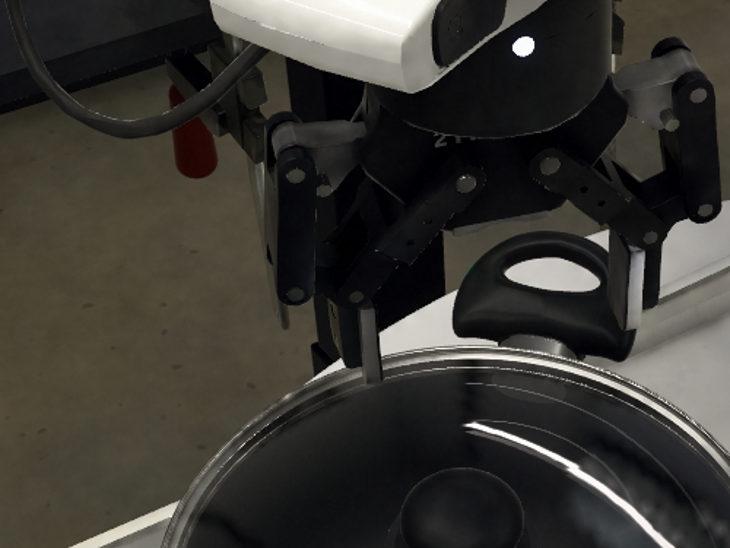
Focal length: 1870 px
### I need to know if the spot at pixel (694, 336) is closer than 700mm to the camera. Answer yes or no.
no

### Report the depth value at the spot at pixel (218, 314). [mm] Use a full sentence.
The range from the camera to the spot at pixel (218, 314) is 1979mm.

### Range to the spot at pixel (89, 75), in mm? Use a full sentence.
From the viewpoint of this photo, the spot at pixel (89, 75) is 915mm away.

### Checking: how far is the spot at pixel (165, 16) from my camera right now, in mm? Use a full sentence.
The depth of the spot at pixel (165, 16) is 916mm.

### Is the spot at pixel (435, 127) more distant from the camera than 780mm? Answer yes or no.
no

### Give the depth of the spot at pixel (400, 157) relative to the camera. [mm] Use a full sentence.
Looking through the camera, the spot at pixel (400, 157) is about 563mm away.

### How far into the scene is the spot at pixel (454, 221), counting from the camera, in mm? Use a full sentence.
Along the camera's viewing axis, the spot at pixel (454, 221) is 585mm out.

